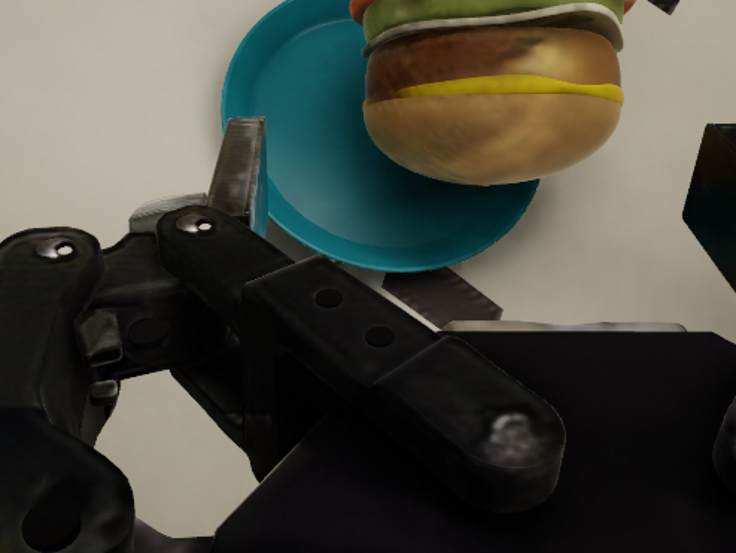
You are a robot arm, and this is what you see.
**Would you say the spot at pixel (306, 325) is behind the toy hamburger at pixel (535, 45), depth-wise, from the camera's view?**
No.

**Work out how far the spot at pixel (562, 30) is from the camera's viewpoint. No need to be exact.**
20 centimeters.

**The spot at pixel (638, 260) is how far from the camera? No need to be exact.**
26 centimeters.

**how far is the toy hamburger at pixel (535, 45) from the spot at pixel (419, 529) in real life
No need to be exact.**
14 centimeters.

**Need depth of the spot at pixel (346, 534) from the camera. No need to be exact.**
8 centimeters.

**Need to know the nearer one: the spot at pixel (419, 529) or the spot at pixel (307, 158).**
The spot at pixel (419, 529).

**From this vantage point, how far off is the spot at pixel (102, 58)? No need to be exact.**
25 centimeters.

